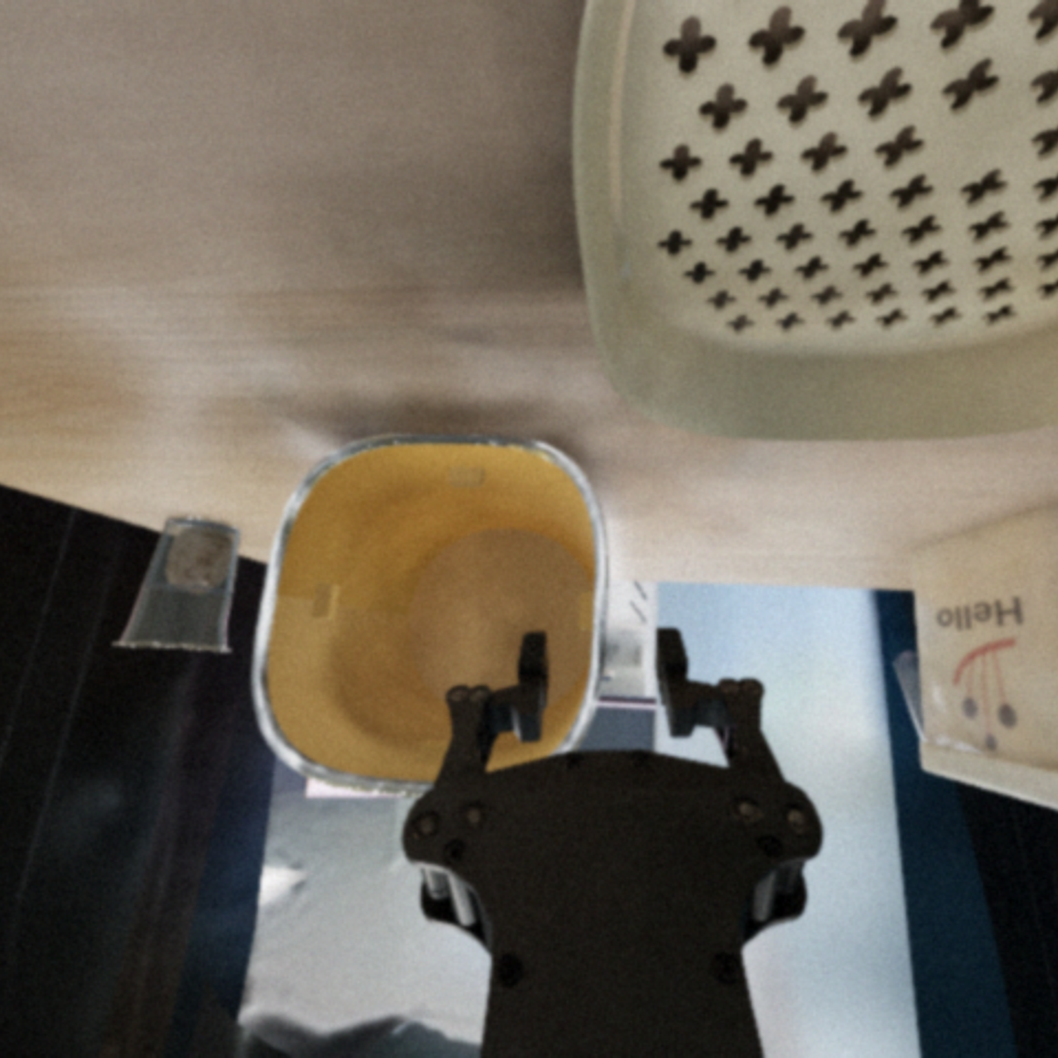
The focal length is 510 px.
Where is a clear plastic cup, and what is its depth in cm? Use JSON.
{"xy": [184, 609], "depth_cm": 35.9}
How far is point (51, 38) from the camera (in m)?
0.084
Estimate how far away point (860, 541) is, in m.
0.352
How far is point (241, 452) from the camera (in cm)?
25.5
